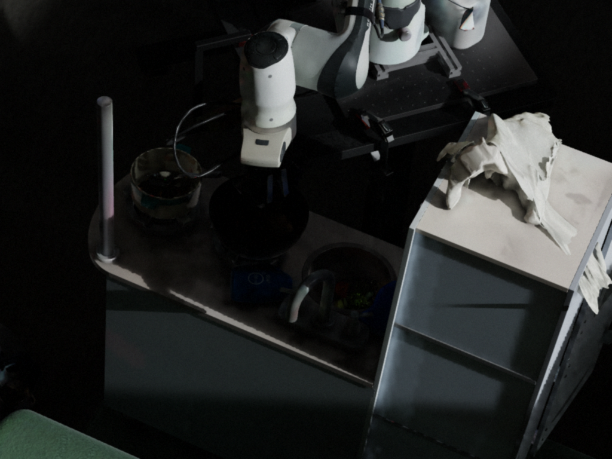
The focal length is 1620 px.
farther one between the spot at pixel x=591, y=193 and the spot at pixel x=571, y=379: the spot at pixel x=571, y=379
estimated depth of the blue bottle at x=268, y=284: 271 cm
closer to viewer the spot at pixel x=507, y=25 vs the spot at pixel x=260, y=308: the spot at pixel x=260, y=308
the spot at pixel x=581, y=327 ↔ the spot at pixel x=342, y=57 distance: 66 cm
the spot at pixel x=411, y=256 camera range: 242 cm
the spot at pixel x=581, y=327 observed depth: 279 cm
